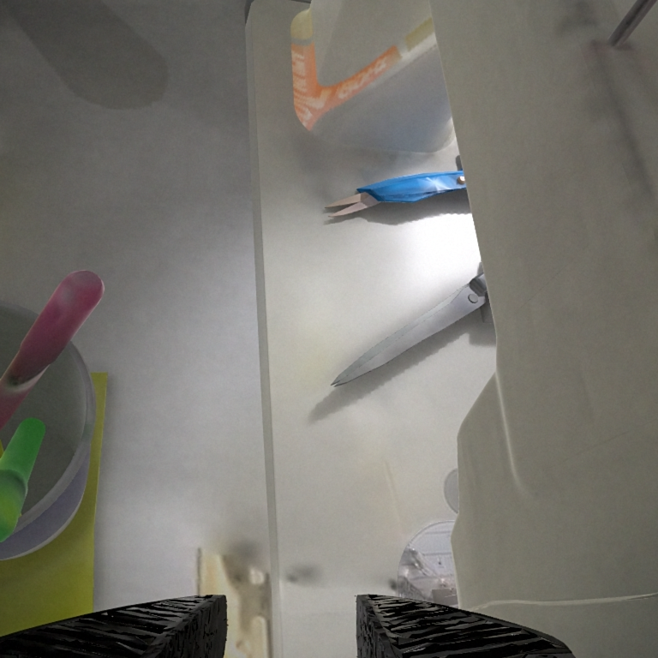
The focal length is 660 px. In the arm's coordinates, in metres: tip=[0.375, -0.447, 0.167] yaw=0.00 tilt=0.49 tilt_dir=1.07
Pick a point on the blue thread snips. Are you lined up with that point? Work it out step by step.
Blue thread snips: at (374, 192)
Going straight down, the gripper lands at: (214, 648)
Offset right in the picture ≈ 0.075 m
Offset up in the picture ≈ 0.250 m
Picture right, in the arm's axes = (cos(yaw), sin(yaw)) = (cos(0.00), sin(0.00)) = (1.000, 0.000)
Picture up, in the arm's axes = (-sin(yaw), cos(yaw)) = (0.000, 1.000)
Move = offset right * picture right + offset up * picture up = 0.075 * (1.000, 0.000) + 0.250 * (0.000, 1.000) = (0.075, 0.250) m
Target = tip + move = (0.375, -0.447) + (0.075, 0.250) = (0.450, -0.197) m
Length of the move = sqrt(0.075^2 + 0.250^2) = 0.261 m
Lined up (within 0.02 m)? 0.261 >= 0.02, so no
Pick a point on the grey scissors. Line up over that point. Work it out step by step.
Grey scissors: at (379, 357)
Going straight down, the gripper lands at: (214, 648)
Offset right in the picture ≈ 0.073 m
Offset up in the picture ≈ 0.138 m
Picture right, in the arm's axes = (cos(yaw), sin(yaw)) = (cos(0.00), sin(0.00)) = (1.000, 0.000)
Picture up, in the arm's axes = (-sin(yaw), cos(yaw)) = (0.000, 1.000)
Move = offset right * picture right + offset up * picture up = 0.073 * (1.000, 0.000) + 0.138 * (0.000, 1.000) = (0.073, 0.138) m
Target = tip + move = (0.375, -0.447) + (0.073, 0.138) = (0.448, -0.309) m
Length of the move = sqrt(0.073^2 + 0.138^2) = 0.156 m
Lined up before the move (within 0.02 m)? 0.156 >= 0.02, so no
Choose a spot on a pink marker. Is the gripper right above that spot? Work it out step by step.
Pink marker: at (52, 341)
Going straight down, the gripper lands at: (214, 648)
Offset right in the picture ≈ -0.068 m
Offset up in the picture ≈ 0.079 m
Picture right, in the arm's axes = (cos(yaw), sin(yaw)) = (cos(0.00), sin(0.00)) = (1.000, 0.000)
Picture up, in the arm's axes = (-sin(yaw), cos(yaw)) = (0.000, 1.000)
Move = offset right * picture right + offset up * picture up = -0.068 * (1.000, 0.000) + 0.079 * (0.000, 1.000) = (-0.068, 0.079) m
Target = tip + move = (0.375, -0.447) + (-0.068, 0.079) = (0.307, -0.368) m
Length of the move = sqrt((-0.068)^2 + 0.079^2) = 0.104 m
Lined up (within 0.02 m)? 0.104 >= 0.02, so no
